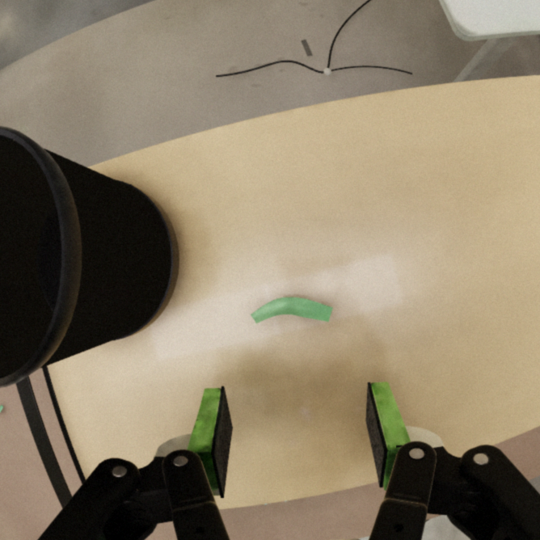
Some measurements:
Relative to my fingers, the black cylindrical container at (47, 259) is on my left.
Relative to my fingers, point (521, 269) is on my right.
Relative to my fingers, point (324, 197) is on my right.
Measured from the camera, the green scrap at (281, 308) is seven inches away.
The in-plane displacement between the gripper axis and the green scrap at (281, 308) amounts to zero inches left and one inch up.
